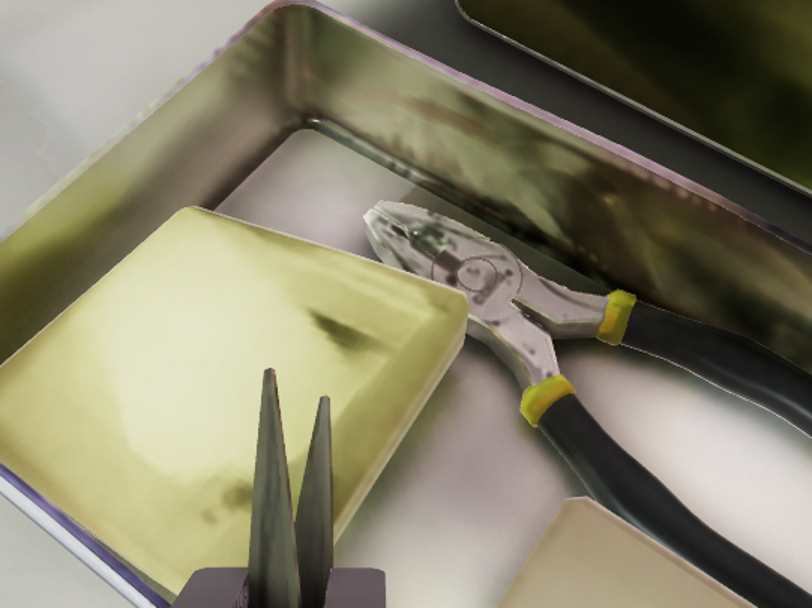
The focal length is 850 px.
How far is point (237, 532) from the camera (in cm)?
17.3
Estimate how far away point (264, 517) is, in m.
0.12
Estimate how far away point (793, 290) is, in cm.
19.3
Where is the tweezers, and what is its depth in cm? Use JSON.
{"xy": [306, 550], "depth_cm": 12.4}
